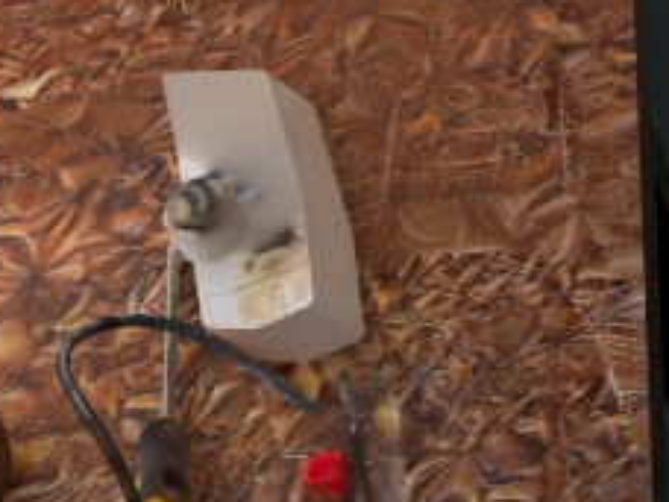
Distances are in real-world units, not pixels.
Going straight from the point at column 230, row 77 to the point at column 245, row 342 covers 0.2 m.
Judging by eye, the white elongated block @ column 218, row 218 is 1.3 m from the camera.
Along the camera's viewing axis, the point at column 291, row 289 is 1.3 m out.
